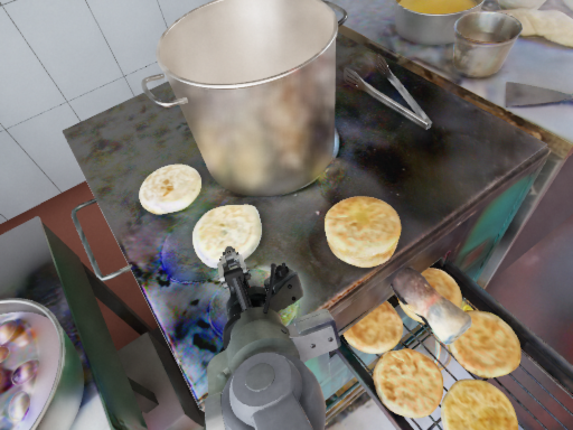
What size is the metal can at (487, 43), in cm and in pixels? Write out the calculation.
Physical span ~ 15.4 cm
Opposite edges: (487, 11), (487, 75)
Span in the image = 75 - 11 = 64 px
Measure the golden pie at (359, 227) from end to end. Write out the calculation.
Physical span ~ 11.7 cm
Opposite edges: (324, 227), (400, 227)
Span in the image = 400 - 324 = 76 px
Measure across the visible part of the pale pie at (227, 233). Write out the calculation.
Physical span ~ 12.0 cm
Opposite edges: (193, 243), (261, 224)
Span in the image = sqrt((261 - 193)**2 + (243 - 224)**2) = 71 px
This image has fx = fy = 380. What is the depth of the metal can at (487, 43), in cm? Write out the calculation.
Distance = focal length * physical span / span in the image = 380 * 15.4 / 64 = 91.4 cm
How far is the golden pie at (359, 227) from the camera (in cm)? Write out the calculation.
Distance = focal length * physical span / span in the image = 380 * 11.7 / 76 = 58.5 cm
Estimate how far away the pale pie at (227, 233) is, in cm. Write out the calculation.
Distance = focal length * physical span / span in the image = 380 * 12.0 / 71 = 64.2 cm
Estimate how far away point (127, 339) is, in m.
1.550
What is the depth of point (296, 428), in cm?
28.7
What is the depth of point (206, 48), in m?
0.735
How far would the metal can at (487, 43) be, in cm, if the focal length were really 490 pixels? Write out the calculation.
Distance = focal length * physical span / span in the image = 490 * 15.4 / 64 = 117.9 cm
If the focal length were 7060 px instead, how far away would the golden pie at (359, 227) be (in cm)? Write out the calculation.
Distance = focal length * physical span / span in the image = 7060 * 11.7 / 76 = 1086.9 cm
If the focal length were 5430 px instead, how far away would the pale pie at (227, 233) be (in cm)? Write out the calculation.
Distance = focal length * physical span / span in the image = 5430 * 12.0 / 71 = 917.7 cm
